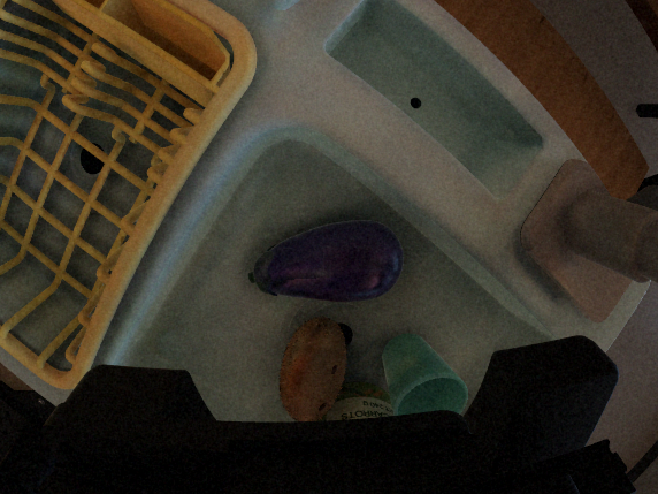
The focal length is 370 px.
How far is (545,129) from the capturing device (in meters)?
0.13

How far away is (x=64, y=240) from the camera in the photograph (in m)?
0.18

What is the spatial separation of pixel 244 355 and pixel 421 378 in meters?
0.11

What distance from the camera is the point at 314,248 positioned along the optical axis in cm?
16.5

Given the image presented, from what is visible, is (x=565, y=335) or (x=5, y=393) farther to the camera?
(x=5, y=393)

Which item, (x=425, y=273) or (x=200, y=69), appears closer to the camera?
(x=200, y=69)

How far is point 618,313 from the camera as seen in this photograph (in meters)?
0.17

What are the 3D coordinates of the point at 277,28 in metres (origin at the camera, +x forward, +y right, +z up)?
(0.112, -0.018, 0.076)

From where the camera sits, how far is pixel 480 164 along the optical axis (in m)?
0.17

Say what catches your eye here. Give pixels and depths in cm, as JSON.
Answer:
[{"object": "purple eggplant", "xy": [347, 267], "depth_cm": 16.1}, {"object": "yellow dish rack", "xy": [130, 15], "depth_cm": 11.5}, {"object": "brown cookie", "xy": [306, 372], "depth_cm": 16.9}]

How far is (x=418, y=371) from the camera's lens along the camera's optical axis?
17.4cm

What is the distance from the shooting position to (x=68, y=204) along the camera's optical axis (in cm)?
17.1

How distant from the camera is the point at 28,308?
14.6 centimetres

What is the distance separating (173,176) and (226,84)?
0.118 feet

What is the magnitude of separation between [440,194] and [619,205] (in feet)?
0.24

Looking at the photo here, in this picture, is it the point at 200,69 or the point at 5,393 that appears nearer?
the point at 200,69

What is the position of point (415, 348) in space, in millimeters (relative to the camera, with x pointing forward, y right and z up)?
(197, 48, -57)

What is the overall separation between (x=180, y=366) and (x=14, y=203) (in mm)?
147
